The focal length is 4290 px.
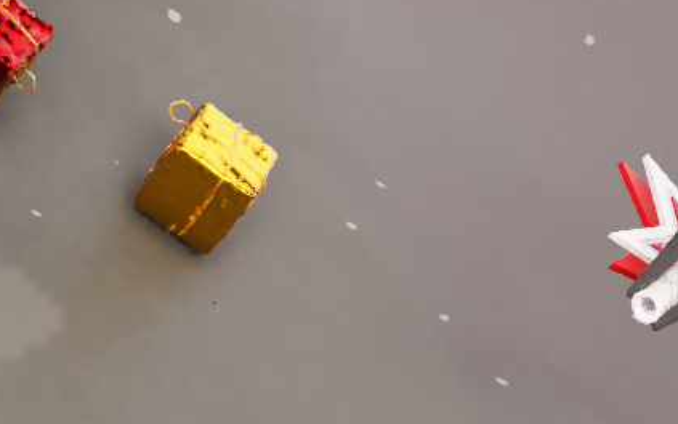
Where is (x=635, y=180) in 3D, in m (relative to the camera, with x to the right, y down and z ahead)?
(0.100, -0.011, 1.446)

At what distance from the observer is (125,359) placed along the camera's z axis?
1440mm

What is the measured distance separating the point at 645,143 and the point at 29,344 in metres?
0.371

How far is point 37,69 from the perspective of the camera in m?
1.521

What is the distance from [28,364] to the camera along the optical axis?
4.630ft

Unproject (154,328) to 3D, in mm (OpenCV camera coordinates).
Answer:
(-63, 40, 1460)

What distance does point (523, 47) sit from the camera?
5.592 ft

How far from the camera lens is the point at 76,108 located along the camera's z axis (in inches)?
59.78

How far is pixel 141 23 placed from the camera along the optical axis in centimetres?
157.4

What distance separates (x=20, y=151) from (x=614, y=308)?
25.9 centimetres

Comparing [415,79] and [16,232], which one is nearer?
[16,232]

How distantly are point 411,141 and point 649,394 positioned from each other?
13.2 cm

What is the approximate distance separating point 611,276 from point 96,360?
0.272m

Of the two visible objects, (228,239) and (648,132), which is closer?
(228,239)

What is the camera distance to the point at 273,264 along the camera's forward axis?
4.986ft

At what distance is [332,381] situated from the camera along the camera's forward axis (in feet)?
4.900

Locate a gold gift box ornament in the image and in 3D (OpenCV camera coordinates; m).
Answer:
[194,199], at (-0.050, -0.004, 1.485)
